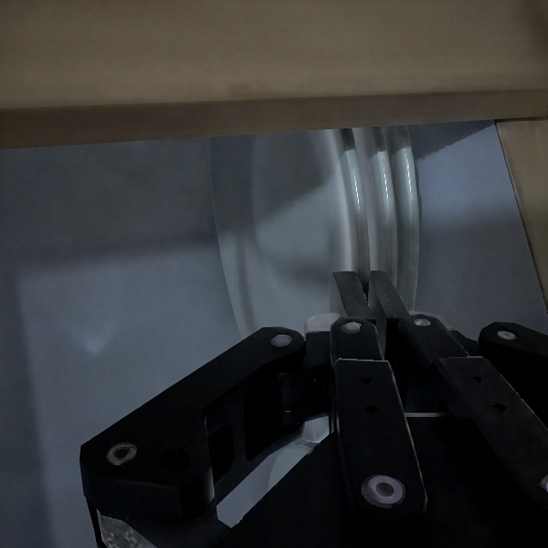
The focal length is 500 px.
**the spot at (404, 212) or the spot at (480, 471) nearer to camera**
spot at (480, 471)

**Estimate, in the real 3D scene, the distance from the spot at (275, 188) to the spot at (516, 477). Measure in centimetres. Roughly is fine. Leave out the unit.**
22

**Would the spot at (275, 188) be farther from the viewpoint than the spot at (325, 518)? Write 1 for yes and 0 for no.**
1

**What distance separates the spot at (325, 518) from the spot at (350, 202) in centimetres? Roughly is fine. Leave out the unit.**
11

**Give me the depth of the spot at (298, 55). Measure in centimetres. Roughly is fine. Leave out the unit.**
11

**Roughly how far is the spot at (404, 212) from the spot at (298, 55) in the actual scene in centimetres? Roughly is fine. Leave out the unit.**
8

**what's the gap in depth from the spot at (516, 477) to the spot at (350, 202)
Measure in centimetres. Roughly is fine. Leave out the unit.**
9

